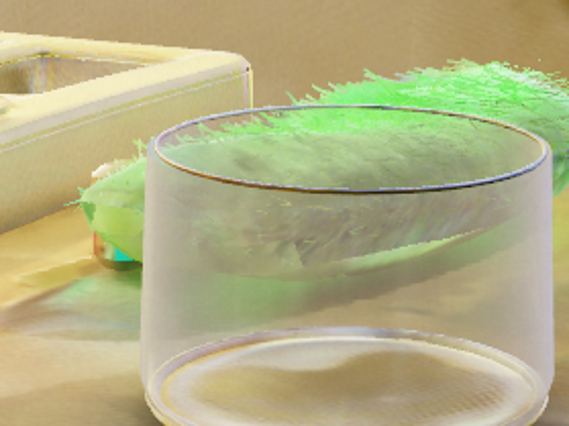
<question>Now determine: the clear tub at <343, 302> or the spot at pixel <1, 139>, which is farther from the camera?
A. the spot at pixel <1, 139>
B. the clear tub at <343, 302></question>
<answer>A. the spot at pixel <1, 139></answer>
<question>Tell me how far into the scene the spot at pixel <70, 70> sits, measured from the camera.
A. 2.047 metres
B. 0.976 metres</question>
<answer>B. 0.976 metres</answer>
<question>What's the distance to the spot at pixel <52, 210> from the camera position?
A. 0.797 metres
B. 0.393 metres
C. 1.135 metres
D. 0.560 metres</question>
<answer>A. 0.797 metres</answer>
<question>How much is the distance from the clear tub at <343, 302> to the spot at pixel <66, 176>?
A. 0.057 metres
B. 0.301 metres
C. 0.173 metres
D. 0.099 metres</question>
<answer>B. 0.301 metres</answer>
<question>Tell me the distance from the viewpoint to the spot at pixel <66, 176>.
A. 0.804 metres
B. 1.679 metres
C. 0.184 metres
D. 0.385 metres</question>
<answer>A. 0.804 metres</answer>
